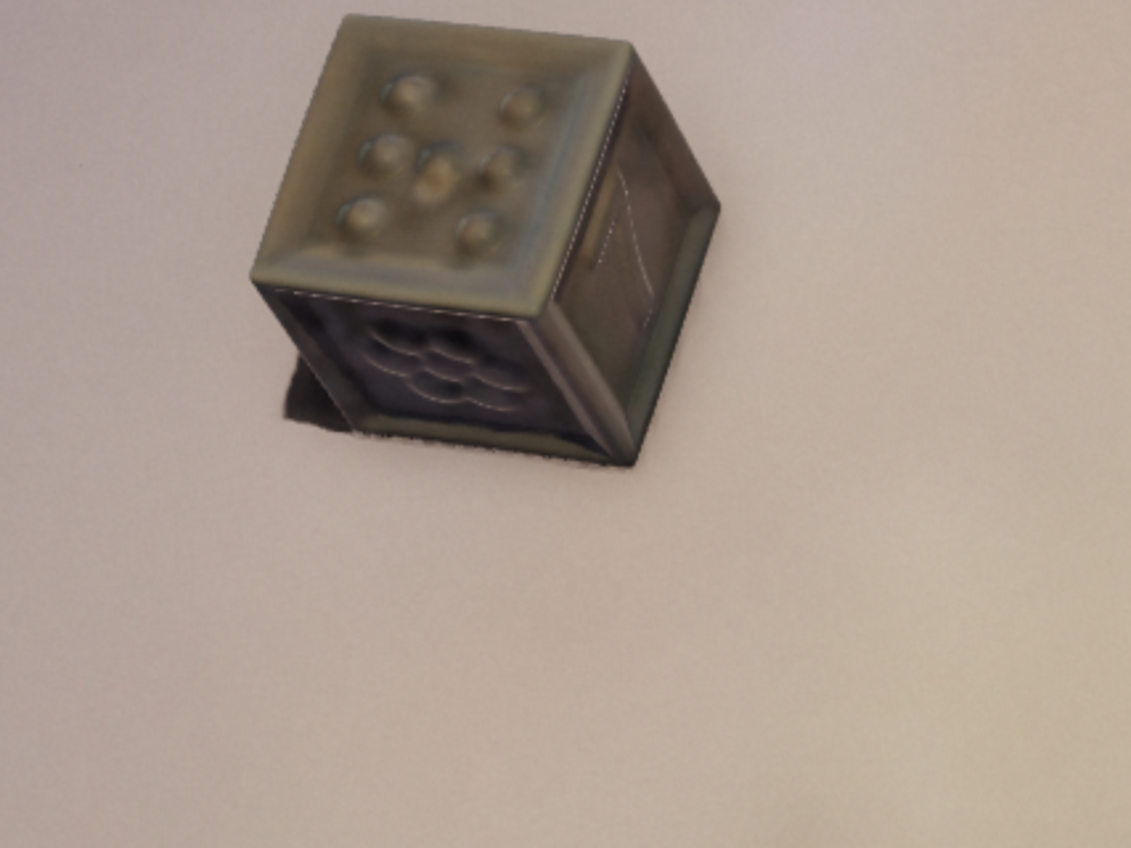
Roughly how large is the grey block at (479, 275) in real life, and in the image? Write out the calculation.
Physical span ~ 7.5 cm
Opposite edges: (457, 444), (513, 29)
Span in pixels = sqrt((513 - 457)**2 + (444 - 29)**2) = 419 px
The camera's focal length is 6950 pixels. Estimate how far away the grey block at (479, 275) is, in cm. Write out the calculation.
Distance = focal length * physical span / span in pixels = 6950 * 7.5 / 419 = 124.4 cm
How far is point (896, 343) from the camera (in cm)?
118.3
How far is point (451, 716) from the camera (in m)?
1.180
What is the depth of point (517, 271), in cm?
115.5
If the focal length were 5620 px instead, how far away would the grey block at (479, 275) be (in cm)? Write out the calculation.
Distance = focal length * physical span / span in pixels = 5620 * 7.5 / 419 = 100.6 cm
